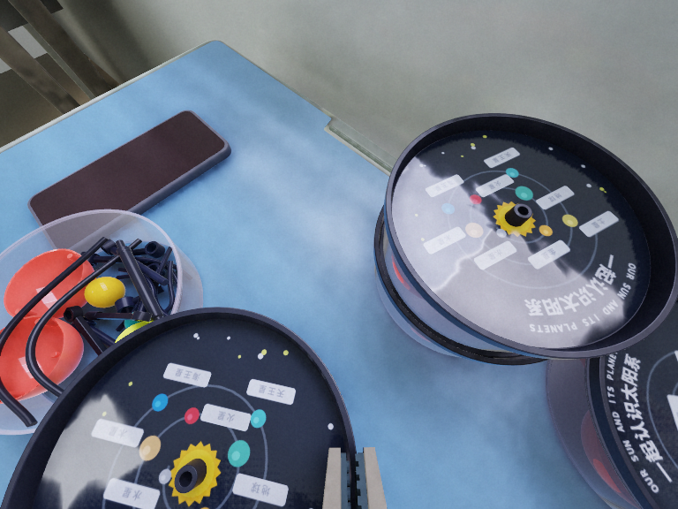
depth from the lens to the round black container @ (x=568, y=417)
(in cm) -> 14.1 centimeters.
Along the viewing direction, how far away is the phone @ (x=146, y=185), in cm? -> 21.8 centimeters.
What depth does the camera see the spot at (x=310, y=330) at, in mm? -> 178 millimeters.
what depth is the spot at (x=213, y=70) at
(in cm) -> 29.5 centimeters.
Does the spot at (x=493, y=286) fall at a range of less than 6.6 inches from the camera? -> Yes.
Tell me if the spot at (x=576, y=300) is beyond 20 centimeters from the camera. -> No.
